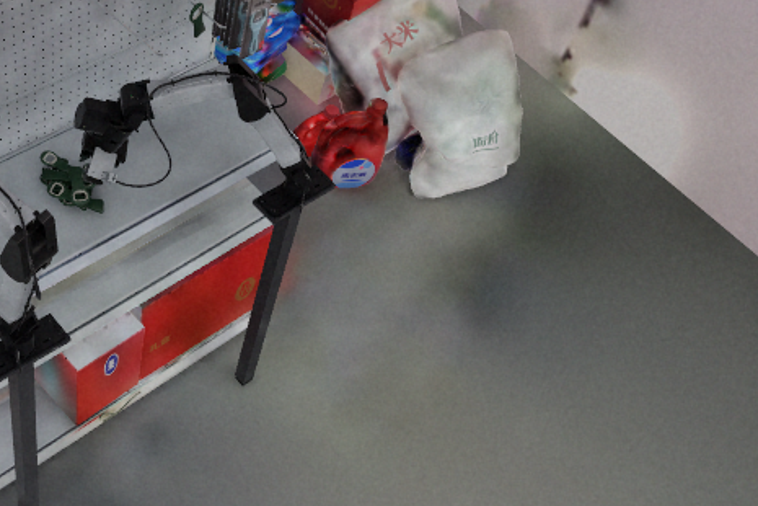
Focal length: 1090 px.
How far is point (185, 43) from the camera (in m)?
2.815
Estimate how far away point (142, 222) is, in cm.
258.6
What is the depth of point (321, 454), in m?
3.333
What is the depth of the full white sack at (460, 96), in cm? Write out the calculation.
True size ≈ 53.5 cm
Edges: (453, 41), (472, 187)
Size in pixels = √((472 − 453)² + (187 − 41)²) = 147 px
Depth = focal length × true size ÷ size in pixels = 1090 × 53.5 ÷ 147 = 396.7 cm
